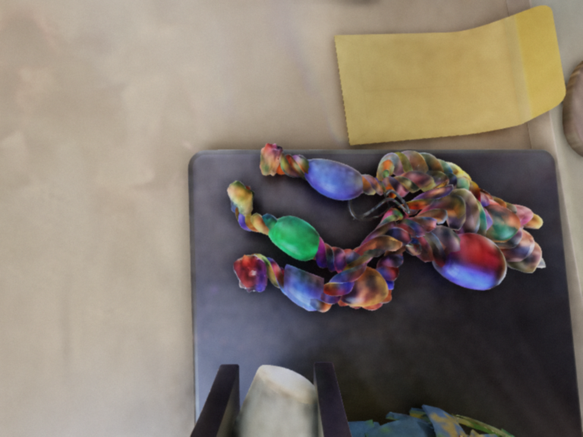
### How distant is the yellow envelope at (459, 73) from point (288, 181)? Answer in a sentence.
I'd say 155 millimeters.

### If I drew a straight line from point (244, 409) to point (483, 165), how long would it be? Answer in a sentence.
That's roughly 189 millimeters.

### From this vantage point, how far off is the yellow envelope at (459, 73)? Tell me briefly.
Maybe 156 millimeters.

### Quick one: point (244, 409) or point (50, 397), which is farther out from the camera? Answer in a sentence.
Point (50, 397) is the farther one.

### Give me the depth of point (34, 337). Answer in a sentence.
I'd say 121 millimeters.

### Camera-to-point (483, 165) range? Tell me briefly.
Estimated at 141 millimeters.

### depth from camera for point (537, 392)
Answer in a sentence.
It's 138 millimeters away.

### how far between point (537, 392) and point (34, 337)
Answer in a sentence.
That's roughly 311 millimeters.

